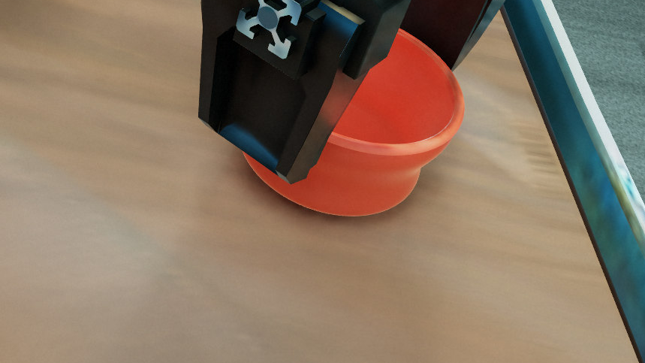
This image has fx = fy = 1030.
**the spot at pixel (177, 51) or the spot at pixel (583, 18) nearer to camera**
the spot at pixel (177, 51)

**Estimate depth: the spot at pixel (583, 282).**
22.6 cm

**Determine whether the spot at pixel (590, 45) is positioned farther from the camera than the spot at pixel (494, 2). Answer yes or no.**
yes

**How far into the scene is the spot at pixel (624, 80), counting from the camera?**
172.7 cm

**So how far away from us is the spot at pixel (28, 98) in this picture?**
21.9 cm

